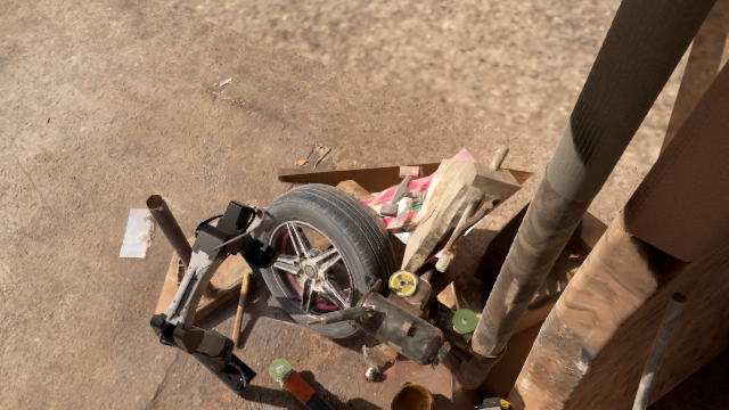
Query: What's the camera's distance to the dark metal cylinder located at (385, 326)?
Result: 1.63 m
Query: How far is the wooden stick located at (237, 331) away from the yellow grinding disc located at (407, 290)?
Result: 0.79 m
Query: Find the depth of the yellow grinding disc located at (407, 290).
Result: 1.76 m
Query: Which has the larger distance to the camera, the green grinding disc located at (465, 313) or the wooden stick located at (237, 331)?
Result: the wooden stick
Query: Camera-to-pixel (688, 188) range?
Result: 0.87 m
